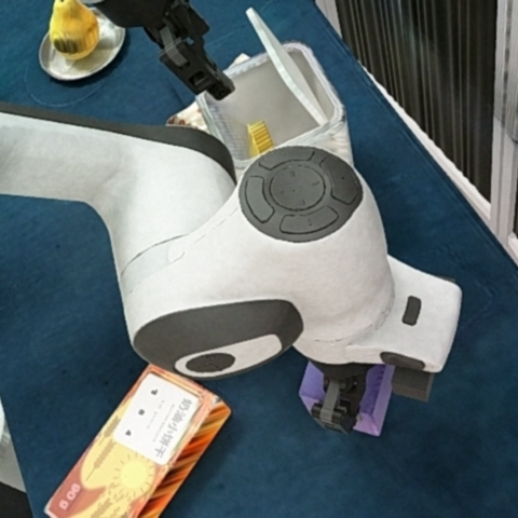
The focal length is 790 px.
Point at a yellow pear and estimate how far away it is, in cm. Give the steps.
Position in the image: (68, 37)
Opposite edges: (49, 29), (99, 29)
Size in the image = 99 - 49 = 50 px
Real size ≈ 7.2 cm
Depth = focal length * real size / size in the image = 790 * 7.2 / 50 = 113.8 cm
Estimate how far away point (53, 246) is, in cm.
106.1
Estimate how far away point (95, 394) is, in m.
0.941
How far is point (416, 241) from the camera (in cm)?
91.1
